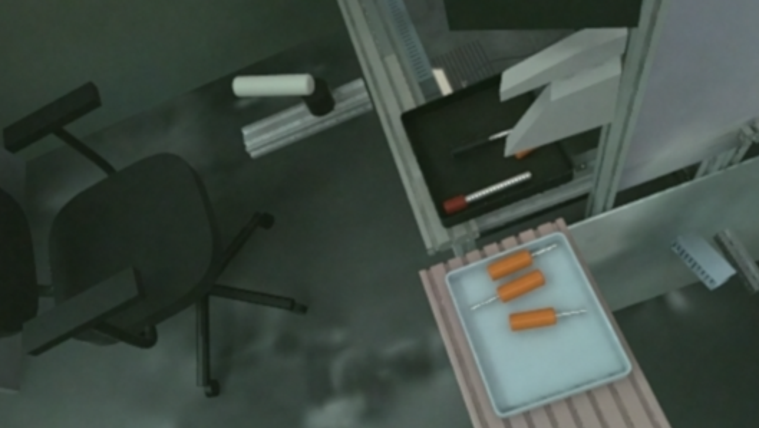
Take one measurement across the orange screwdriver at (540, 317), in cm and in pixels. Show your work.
Physical size ≈ 10.9 cm
Edges: (509, 323), (586, 310)
Apparent size = √((586 - 509)² + (323 - 310)²) = 78 px
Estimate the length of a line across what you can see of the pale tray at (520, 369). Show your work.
Physical size ≈ 23.0 cm
Edges: (510, 249), (566, 397)
Apparent size = √((566 - 510)² + (397 - 249)²) = 158 px
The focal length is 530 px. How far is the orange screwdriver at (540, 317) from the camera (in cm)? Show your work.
Depth = focal length · physical size / apparent size = 530 · 10.9 / 78 = 74.1 cm
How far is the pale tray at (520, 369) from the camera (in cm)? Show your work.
Depth = focal length · physical size / apparent size = 530 · 23.0 / 158 = 77.2 cm
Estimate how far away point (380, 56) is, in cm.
106.7
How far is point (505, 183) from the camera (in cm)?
84.9
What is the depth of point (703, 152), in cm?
86.2
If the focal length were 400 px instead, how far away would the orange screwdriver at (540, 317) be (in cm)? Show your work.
Depth = focal length · physical size / apparent size = 400 · 10.9 / 78 = 55.9 cm
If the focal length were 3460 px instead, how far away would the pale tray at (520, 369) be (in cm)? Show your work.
Depth = focal length · physical size / apparent size = 3460 · 23.0 / 158 = 503.7 cm
